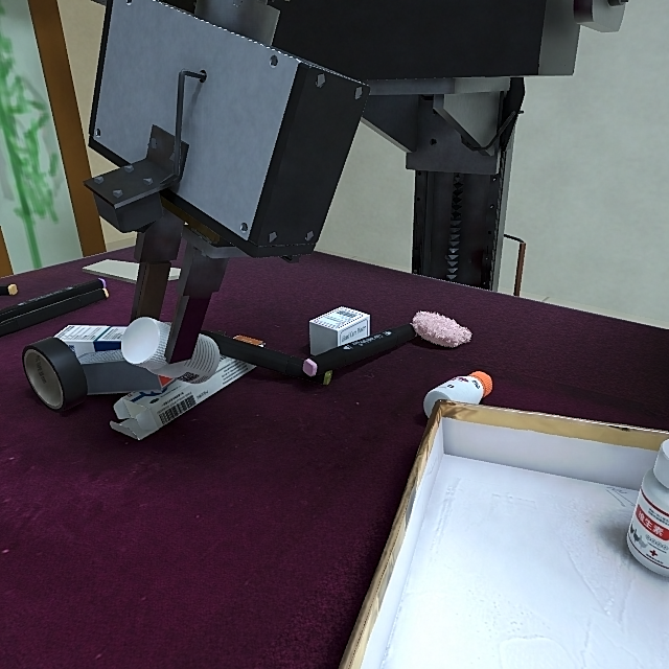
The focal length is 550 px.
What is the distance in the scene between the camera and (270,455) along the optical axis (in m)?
0.38

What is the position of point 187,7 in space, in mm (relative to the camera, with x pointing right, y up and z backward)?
(-198, 440, -739)

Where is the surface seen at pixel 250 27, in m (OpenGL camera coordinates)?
(-0.038, 0.137, -0.245)

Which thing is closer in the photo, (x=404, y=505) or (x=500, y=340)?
(x=404, y=505)

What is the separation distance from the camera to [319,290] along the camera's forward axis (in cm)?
67.3

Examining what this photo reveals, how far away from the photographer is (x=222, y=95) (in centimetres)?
24.1

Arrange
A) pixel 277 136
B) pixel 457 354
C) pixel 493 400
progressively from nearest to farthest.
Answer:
1. pixel 277 136
2. pixel 493 400
3. pixel 457 354

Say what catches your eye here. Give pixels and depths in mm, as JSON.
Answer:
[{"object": "pink plush charm", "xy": [435, 329], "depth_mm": 510}, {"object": "black tape roll", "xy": [55, 393], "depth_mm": 443}]

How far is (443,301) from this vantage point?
0.63 m

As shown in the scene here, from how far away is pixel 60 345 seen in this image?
41.5 cm

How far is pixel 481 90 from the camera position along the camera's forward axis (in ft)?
2.07

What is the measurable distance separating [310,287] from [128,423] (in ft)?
1.05

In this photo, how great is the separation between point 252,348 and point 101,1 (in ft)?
2.00

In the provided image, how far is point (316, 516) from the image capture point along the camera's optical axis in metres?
0.32

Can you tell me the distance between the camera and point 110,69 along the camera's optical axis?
0.28m

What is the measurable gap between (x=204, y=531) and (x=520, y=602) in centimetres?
17.1

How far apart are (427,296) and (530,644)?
0.45 m

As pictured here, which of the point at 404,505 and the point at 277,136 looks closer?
the point at 277,136
